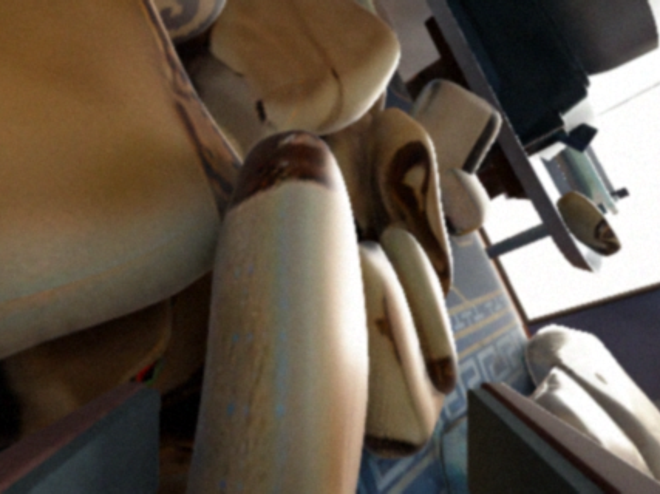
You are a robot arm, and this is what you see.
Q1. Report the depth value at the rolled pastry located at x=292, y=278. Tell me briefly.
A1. Around 7.8 centimetres.

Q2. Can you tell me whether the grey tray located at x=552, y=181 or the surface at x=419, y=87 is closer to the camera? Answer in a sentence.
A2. The surface at x=419, y=87 is closer.

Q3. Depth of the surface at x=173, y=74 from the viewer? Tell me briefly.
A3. Around 10.3 centimetres.

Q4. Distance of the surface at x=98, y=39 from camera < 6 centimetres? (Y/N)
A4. N

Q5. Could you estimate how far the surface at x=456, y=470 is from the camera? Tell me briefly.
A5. About 26.6 centimetres.

